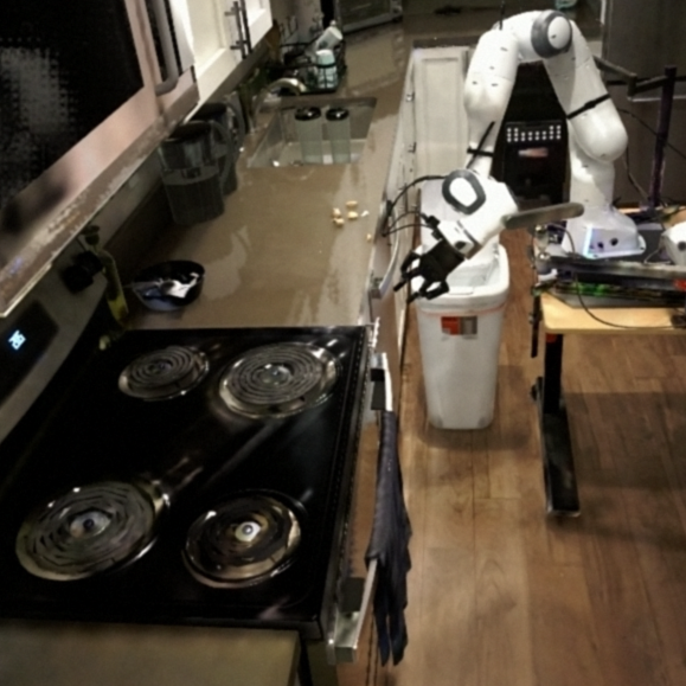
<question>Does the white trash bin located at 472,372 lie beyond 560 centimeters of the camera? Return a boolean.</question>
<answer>false</answer>
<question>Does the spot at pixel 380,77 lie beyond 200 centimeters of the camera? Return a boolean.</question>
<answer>true</answer>
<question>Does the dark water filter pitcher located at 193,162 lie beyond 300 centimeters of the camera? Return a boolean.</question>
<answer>false</answer>
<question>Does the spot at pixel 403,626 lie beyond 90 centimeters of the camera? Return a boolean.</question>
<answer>true</answer>
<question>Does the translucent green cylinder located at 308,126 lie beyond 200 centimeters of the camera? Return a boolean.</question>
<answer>true</answer>
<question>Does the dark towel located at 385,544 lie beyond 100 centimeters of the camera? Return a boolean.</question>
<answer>true</answer>
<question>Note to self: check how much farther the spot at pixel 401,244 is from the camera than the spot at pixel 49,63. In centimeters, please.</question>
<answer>about 214 centimeters</answer>
